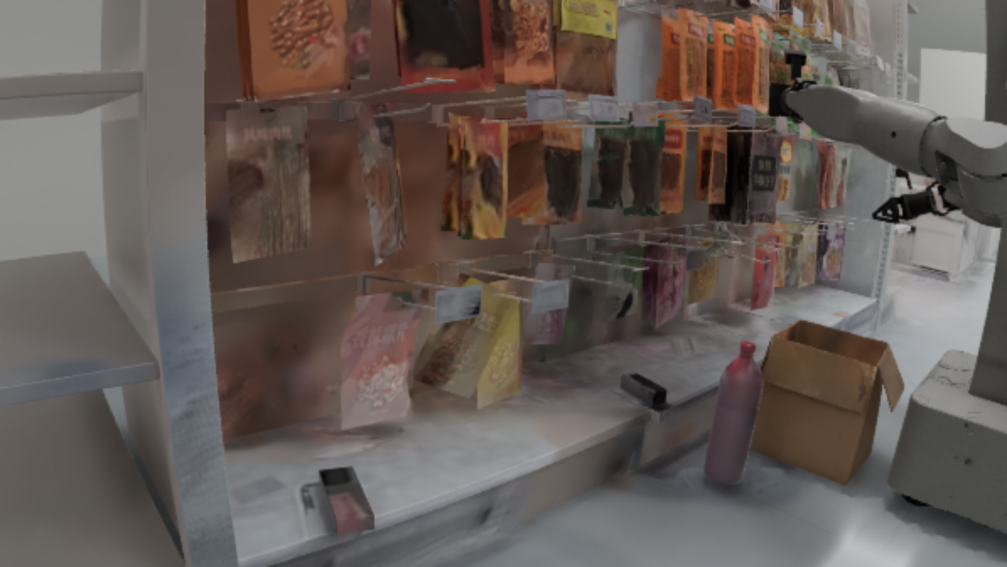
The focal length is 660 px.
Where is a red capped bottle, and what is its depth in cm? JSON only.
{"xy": [736, 400], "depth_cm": 114.4}
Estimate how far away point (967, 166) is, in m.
0.634
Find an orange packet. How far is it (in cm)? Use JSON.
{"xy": [297, 32], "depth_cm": 79.7}
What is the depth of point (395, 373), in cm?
107.6
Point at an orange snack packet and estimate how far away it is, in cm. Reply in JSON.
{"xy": [694, 53], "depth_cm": 142.9}
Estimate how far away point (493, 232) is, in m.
1.122
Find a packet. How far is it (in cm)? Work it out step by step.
Position in the image: (284, 152)
Endpoints: (265, 108), (272, 254)
Size in the image = √((272 - 265)² + (254 - 108)²) = 146 px
Actual size ≈ 21.4 cm
Distance from the camera = focal length · actual size / size in the image = 660 · 21.4 / 146 = 96.7 cm
